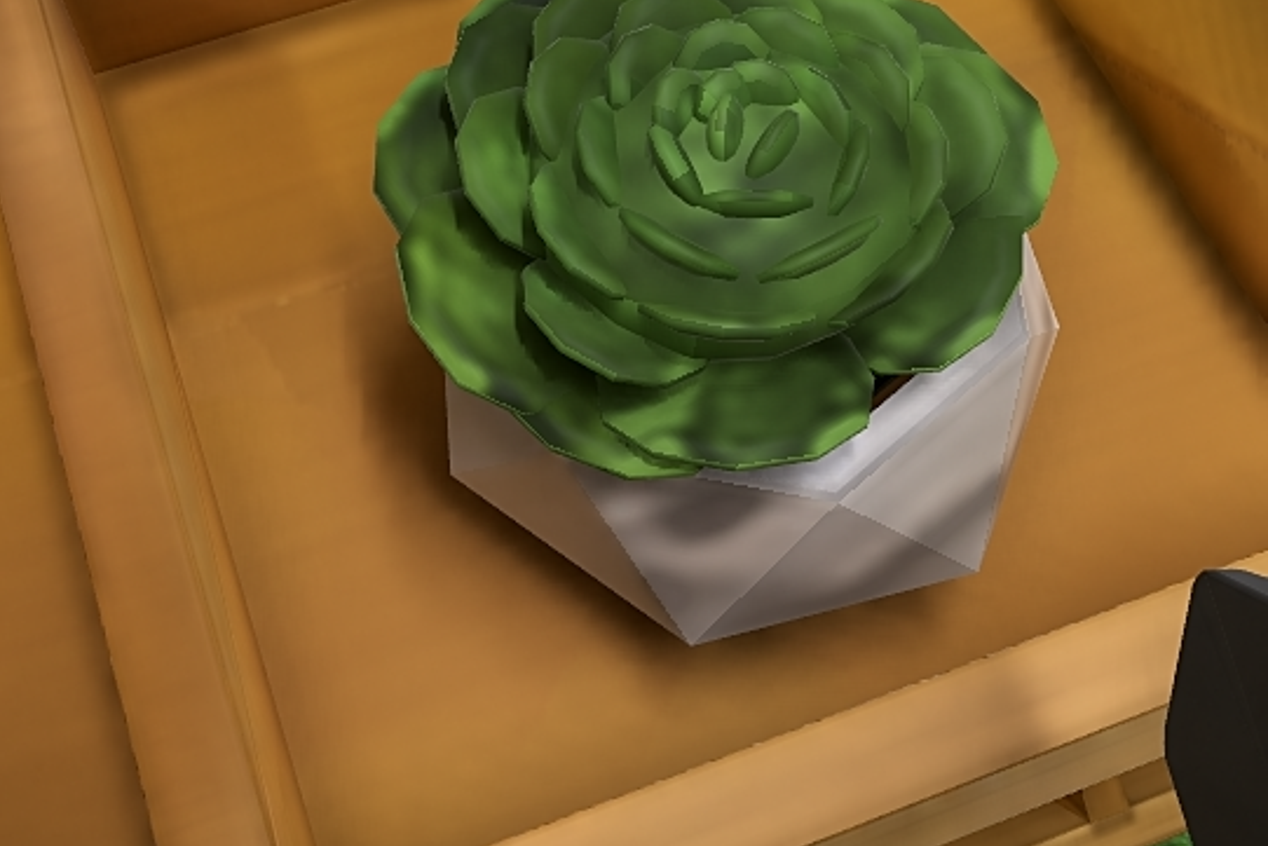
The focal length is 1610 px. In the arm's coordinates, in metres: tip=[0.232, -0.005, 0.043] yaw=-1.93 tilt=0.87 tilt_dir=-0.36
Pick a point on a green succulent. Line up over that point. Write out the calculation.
Green succulent: at (648, 219)
Going straight down, the gripper lands at: (506, 821)
Gap right in the picture ≈ 0.012 m
Gap up in the picture ≈ 0.044 m
Picture right, in the arm's axes = (cos(yaw), sin(yaw)) = (cos(-1.93), sin(-1.93)) = (-0.352, -0.936)
Picture up, in the arm's axes = (-sin(yaw), cos(yaw)) = (0.936, -0.352)
Move = gap right × picture right + gap up × picture up = 0.012 × (-0.352, -0.936) + 0.044 × (0.936, -0.352) = (0.037, -0.027) m
Target = tip + move = (0.232, -0.005) + (0.037, -0.027) = (0.269, -0.032) m
Distance to move = √(0.037² + (-0.027)²) = 0.046 m
Already lined up (within 0.02 m)? 0.046 ≥ 0.02, so no
